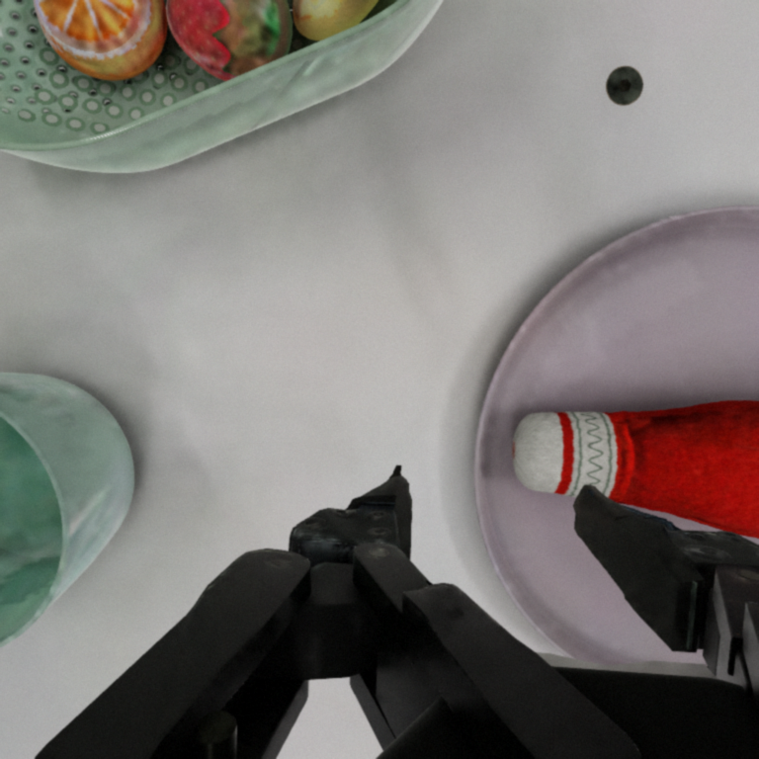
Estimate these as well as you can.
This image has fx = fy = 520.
the surface at (x=756, y=123) L/R of the gripper: Right
fingertip aim correction toward the surface at (x=734, y=101): Right: 143 mm, up: 180 mm
jaw tip to the surface at (x=446, y=393) distance: 110 mm
